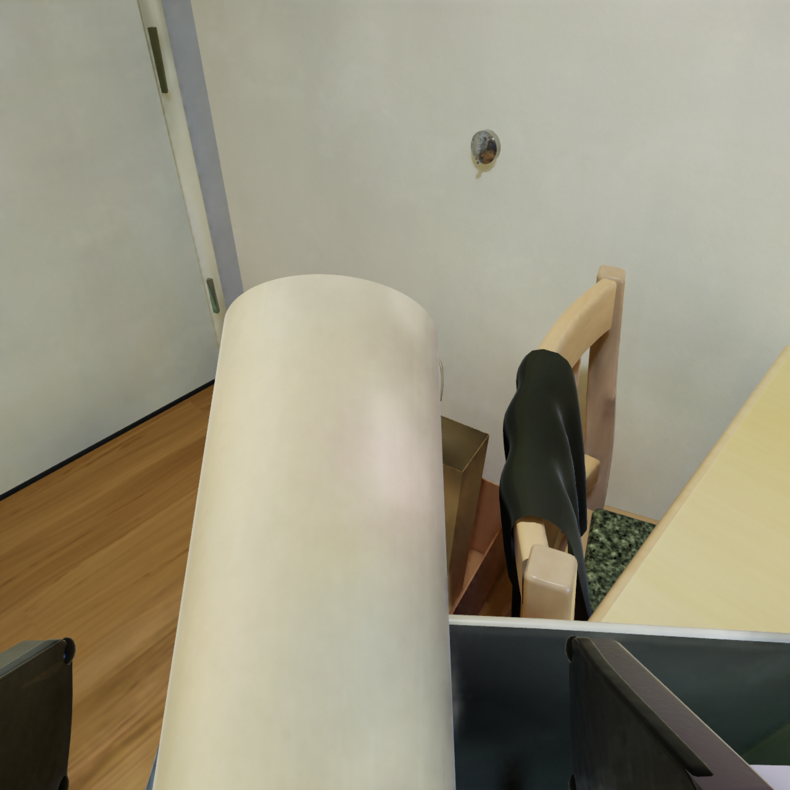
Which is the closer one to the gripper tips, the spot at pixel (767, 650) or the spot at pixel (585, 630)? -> the spot at pixel (585, 630)
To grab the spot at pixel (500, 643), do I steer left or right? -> right
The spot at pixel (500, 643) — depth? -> 12.7 cm
